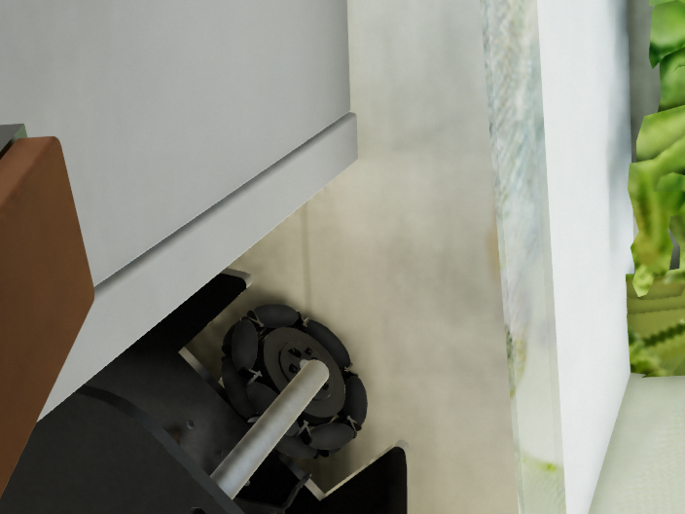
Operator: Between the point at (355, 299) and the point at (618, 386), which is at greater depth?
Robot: The point at (355, 299)
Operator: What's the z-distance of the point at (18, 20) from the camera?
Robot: About 0.445 m
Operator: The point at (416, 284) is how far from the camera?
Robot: About 0.867 m
